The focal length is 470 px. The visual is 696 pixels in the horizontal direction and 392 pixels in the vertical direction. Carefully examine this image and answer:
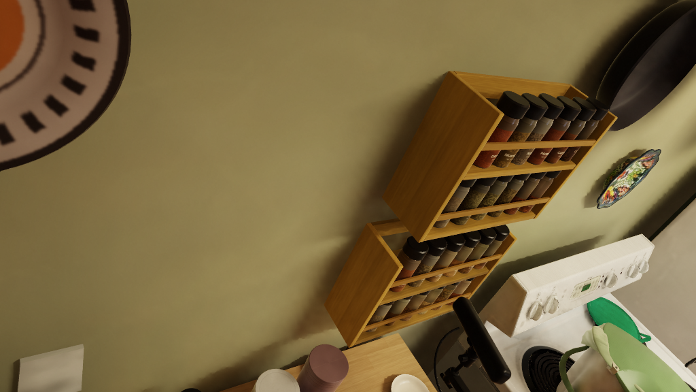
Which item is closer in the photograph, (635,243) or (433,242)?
(433,242)

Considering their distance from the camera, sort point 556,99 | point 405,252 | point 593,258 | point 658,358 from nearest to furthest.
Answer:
point 556,99 < point 405,252 < point 658,358 < point 593,258

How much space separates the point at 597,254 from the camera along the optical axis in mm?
1403

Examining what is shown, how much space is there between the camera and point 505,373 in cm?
75.3

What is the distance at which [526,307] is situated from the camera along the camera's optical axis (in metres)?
1.171

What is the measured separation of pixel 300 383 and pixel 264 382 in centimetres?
7.7

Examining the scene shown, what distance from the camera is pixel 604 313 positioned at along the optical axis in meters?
1.587

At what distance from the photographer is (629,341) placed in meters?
1.148

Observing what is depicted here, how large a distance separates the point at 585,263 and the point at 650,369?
0.336 m

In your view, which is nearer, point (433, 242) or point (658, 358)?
point (433, 242)

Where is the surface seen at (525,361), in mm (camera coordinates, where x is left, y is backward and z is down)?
(-489, -1303, 455)

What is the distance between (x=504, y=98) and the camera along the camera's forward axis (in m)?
0.634

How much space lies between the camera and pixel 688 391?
3.578 feet

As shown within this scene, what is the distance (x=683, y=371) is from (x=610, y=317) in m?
0.270

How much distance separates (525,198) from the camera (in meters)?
0.850

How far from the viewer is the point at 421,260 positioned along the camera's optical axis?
33.08 inches

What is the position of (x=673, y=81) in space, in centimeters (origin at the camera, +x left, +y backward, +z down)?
(-65.9, -95.6, -23.2)

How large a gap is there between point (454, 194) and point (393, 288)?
22.7cm

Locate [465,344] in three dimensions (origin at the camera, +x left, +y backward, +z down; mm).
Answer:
(-325, -1310, 412)

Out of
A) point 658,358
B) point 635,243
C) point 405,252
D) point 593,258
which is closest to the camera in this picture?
point 405,252

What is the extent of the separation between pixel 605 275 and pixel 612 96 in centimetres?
79.6

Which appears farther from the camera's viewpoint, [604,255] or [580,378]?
[604,255]

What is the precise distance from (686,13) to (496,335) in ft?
2.979
